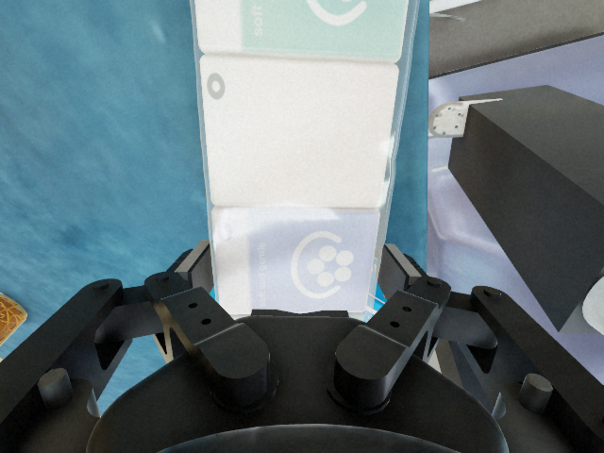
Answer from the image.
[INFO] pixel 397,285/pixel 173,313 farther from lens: pixel 397,285
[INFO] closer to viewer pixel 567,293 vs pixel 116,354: pixel 116,354
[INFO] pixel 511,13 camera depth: 70 cm
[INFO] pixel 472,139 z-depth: 46 cm
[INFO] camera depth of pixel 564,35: 71 cm
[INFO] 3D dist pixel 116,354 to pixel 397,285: 11 cm
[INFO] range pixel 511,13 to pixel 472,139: 51 cm
